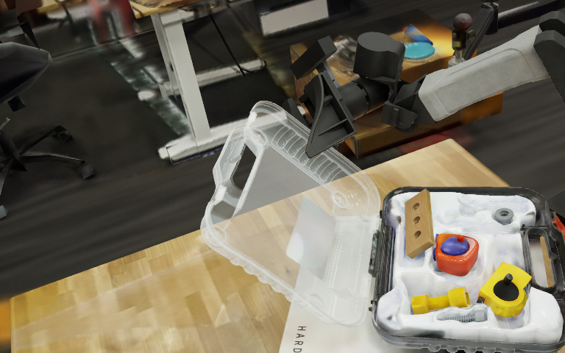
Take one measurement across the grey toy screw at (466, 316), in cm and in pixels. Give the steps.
Real span ≈ 4.5 cm
Edge pixels: (444, 318), (483, 315)
Apparent span = sqrt((483 - 444)^2 + (318 - 315)^2) = 39 px
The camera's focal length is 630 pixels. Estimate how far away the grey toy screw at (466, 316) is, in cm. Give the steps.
Depth = focal length * real span / apparent span = 630 * 4.5 / 39 = 72.7 cm
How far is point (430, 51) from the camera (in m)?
2.464
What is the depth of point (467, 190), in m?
0.933
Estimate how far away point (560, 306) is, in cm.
75.0
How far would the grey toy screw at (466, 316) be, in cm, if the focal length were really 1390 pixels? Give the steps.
Depth = focal length * real span / apparent span = 1390 * 4.5 / 39 = 160.4 cm
